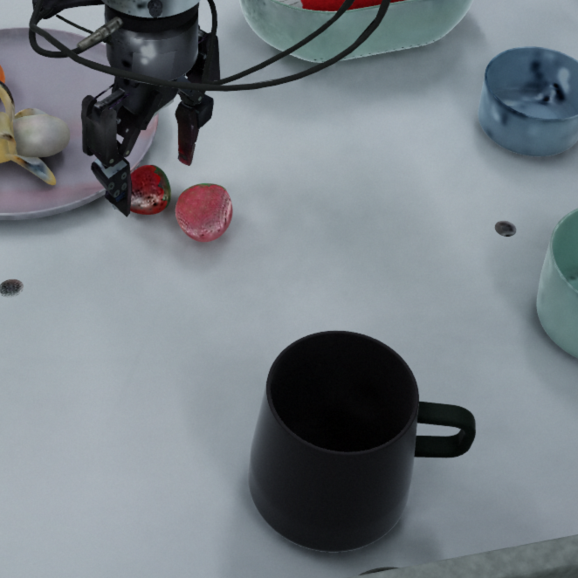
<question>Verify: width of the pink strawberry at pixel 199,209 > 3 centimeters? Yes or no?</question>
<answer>Yes.</answer>
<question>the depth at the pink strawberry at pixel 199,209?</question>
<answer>The camera is 109.8 centimeters from the pink strawberry at pixel 199,209.</answer>
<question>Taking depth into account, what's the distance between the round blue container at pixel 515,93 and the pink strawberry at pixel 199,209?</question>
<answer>About 38.6 centimeters apart.</answer>
